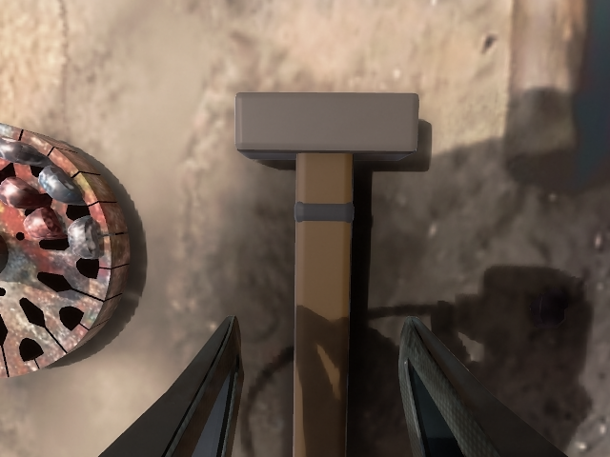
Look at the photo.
(1) the camera and point x=320, y=145 less than 5 centimetres apart?
Solution: No.
(2) Nearer to camera: point x=236, y=391, or the hammer seen at x=320, y=346? Answer in a sentence.
Solution: Comparing point x=236, y=391 with the hammer seen at x=320, y=346, the nearer to the camera is point x=236, y=391.
(3) Please report the distance between the lens and point x=182, y=387. Report lengths in centimeters. Answer in a sentence.
Solution: The camera is separated from point x=182, y=387 by 7.0 centimetres.
(4) How far apart are the hammer seen at x=320, y=346 and point x=236, y=391 in real space, point to point in centimeters? Answer in a sentence.
Solution: The distance from the hammer seen at x=320, y=346 to point x=236, y=391 is 5.2 centimetres.
(5) Which is at less depth: point x=307, y=330 or point x=421, y=419? Answer in a sentence.
Solution: Of point x=421, y=419 and point x=307, y=330, the one nearer the lens is point x=421, y=419.
(6) Can you tell me which is farther away, point x=329, y=120 or point x=219, y=425? Answer in a sentence.
Solution: Of point x=329, y=120 and point x=219, y=425, the one sitting further away is point x=329, y=120.
